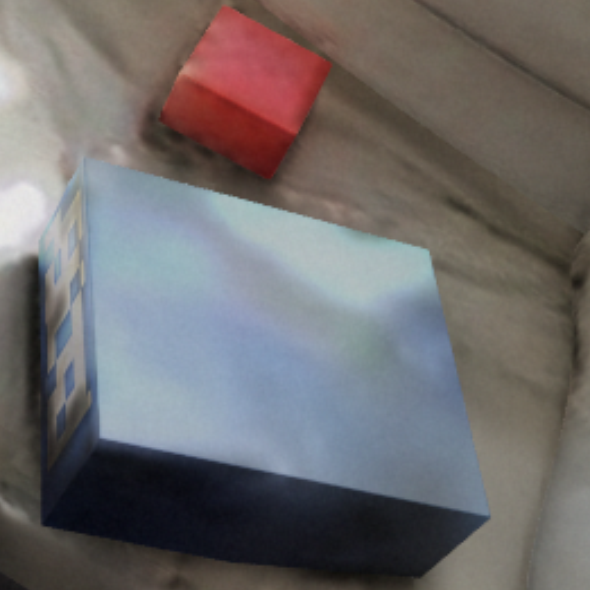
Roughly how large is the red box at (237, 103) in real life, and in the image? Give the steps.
True span ≈ 12.6 cm
Edges: (212, 151), (276, 33)
Apparent span = sqrt((276 - 212)^2 + (151 - 33)^2) = 134 px
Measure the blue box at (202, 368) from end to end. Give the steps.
True span ≈ 32.9 cm
Edges: (41, 337), (467, 419)
Apparent span = sqrt((467 - 41)^2 + (419 - 337)^2) = 434 px
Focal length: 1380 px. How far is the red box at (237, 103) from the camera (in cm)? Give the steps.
Distance = focal length * true span / apparent span = 1380 * 12.6 / 134 = 129.8 cm
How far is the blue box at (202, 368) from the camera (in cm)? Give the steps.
Distance = focal length * true span / apparent span = 1380 * 32.9 / 434 = 104.6 cm
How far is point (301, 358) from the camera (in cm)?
101.6
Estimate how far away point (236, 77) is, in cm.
121.4
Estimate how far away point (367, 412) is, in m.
1.012
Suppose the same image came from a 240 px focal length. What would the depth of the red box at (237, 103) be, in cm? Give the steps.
Distance = focal length * true span / apparent span = 240 * 12.6 / 134 = 22.6 cm
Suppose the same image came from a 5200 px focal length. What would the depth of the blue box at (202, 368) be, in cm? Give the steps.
Distance = focal length * true span / apparent span = 5200 * 32.9 / 434 = 394.2 cm
